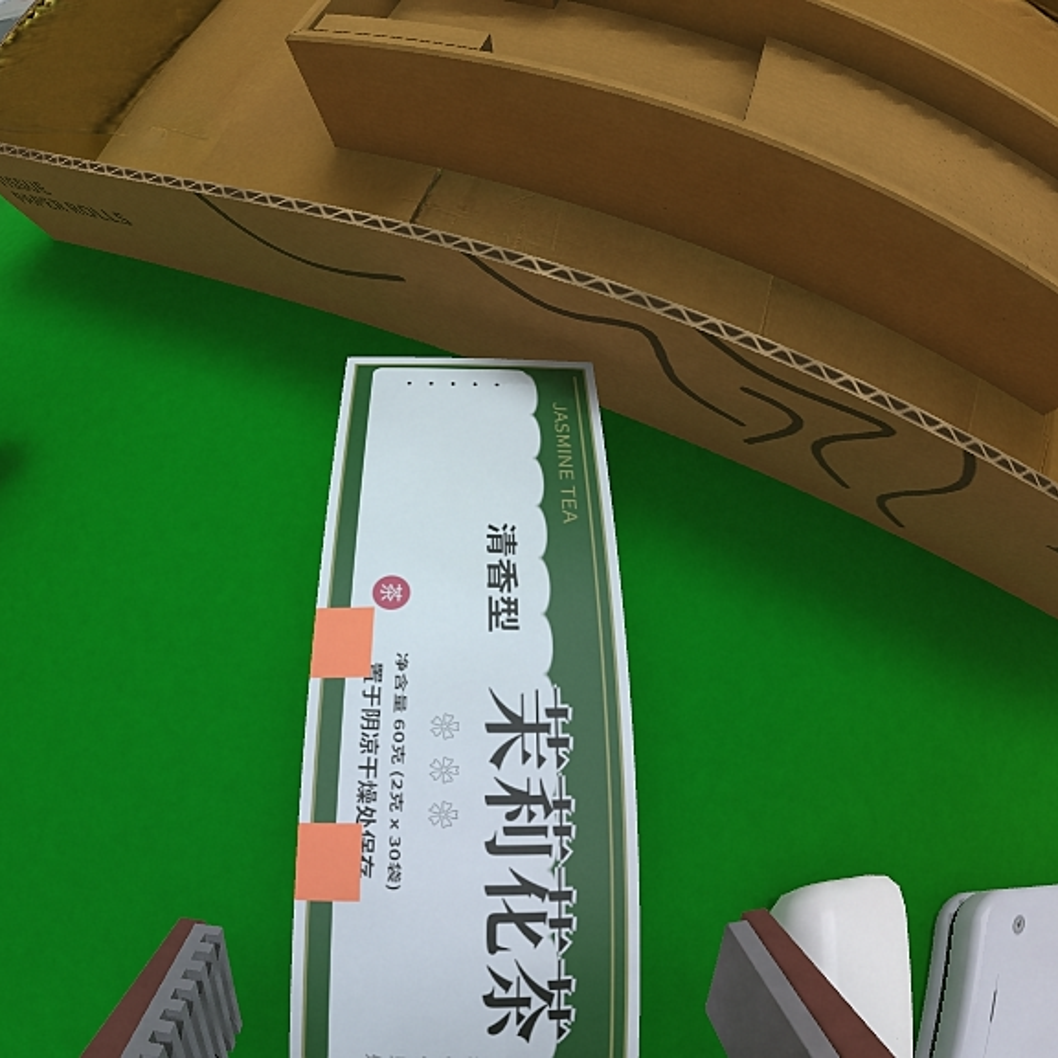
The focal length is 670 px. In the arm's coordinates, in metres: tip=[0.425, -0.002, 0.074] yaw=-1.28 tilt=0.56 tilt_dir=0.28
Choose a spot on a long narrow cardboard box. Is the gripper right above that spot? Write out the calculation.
Long narrow cardboard box: at (689, 109)
Spot straight below the gripper: (472, 971)
Gap right in the image ≈ 0.056 m
Gap up in the image ≈ 0.173 m
Image right, in the arm's axes = (cos(yaw), sin(yaw)) = (cos(-1.28), sin(-1.28)) = (0.287, -0.958)
Image up, in the arm's axes = (-sin(yaw), cos(yaw)) = (0.958, 0.287)
Move = gap right * image right + gap up * image up = 0.056 * (0.287, -0.958) + 0.173 * (0.958, 0.287) = (0.182, -0.004) m
New position = tip + move = (0.425, -0.002) + (0.182, -0.004) = (0.607, -0.006) m
Distance to move = sqrt(0.182^2 + (-0.004)^2) = 0.182 m
Lined up (within 0.02 m)? 0.182 >= 0.02, so no
